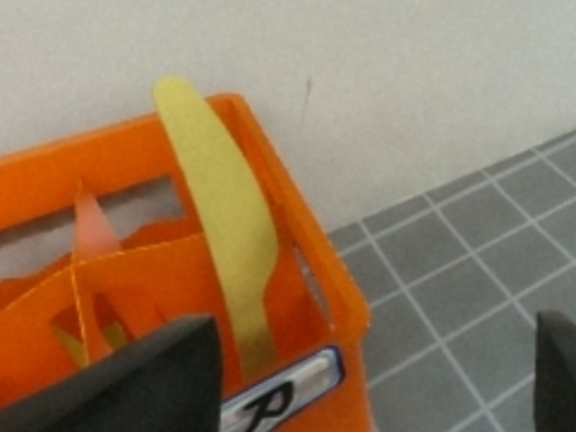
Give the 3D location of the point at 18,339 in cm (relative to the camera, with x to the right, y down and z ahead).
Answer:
(-7.3, 3.3, 18.8)

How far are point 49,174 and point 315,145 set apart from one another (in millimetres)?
132

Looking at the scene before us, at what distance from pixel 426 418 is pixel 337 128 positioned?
159mm

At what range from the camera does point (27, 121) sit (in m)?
0.250

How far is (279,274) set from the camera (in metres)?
0.211

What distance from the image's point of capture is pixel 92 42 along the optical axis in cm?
23.3

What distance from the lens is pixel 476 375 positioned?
249mm

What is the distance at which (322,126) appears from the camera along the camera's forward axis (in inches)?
11.64

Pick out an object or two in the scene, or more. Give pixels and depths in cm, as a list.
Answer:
- yellow knife (243, 226): 18.4 cm

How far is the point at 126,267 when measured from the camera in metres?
0.183

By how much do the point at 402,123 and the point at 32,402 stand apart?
0.274 meters

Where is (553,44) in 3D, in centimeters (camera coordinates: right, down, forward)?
(18.7, -12.0, 30.6)

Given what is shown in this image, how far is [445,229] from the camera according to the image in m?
0.314

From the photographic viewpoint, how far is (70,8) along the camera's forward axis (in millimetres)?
222
